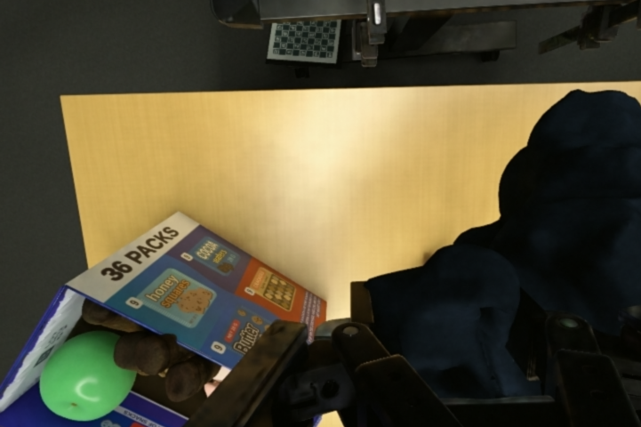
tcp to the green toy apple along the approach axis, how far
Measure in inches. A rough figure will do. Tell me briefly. It's 6 in.
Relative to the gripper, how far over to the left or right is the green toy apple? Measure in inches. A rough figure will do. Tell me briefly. Best guess: 10 in to the left.
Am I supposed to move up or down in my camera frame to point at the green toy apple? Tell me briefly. Down, in the camera frame.
